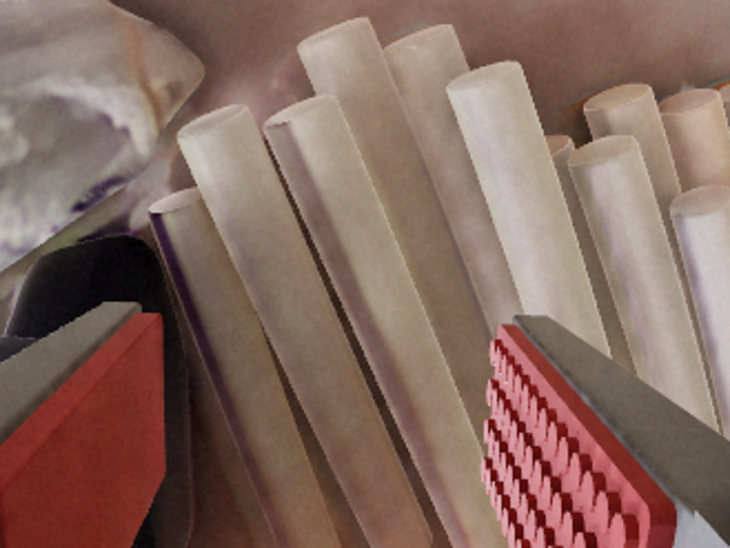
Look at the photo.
1. What distance separates the spot at (611,156) from the camera in inches? Tell me briefly.
Around 10.0 in.
2. Tell me the distance from the camera to the white candle at (717,291). [inches] Tell me briefly.
It's 10.6 in away.
3. Find the real distance, not the image one, between the white candle at (717,291) and the spot at (722,311). [inches] Tell me briefly.
I get 0.3 in.
4. Nearer to camera: the spot at (500,460), or the spot at (722,311)? Tell me briefly.
Pretty sure it's the spot at (500,460).
5. Tell me the distance from the viewpoint to the spot at (720,134). [inches] Tell me briefly.
The spot at (720,134) sits about 10.6 in away.
6. The spot at (500,460) is how far from the spot at (613,194) in inches? Tell me briefly.
Approximately 6.8 in.
7. is the spot at (613,194) further away than 4.7 in from cam
True or false?
True.
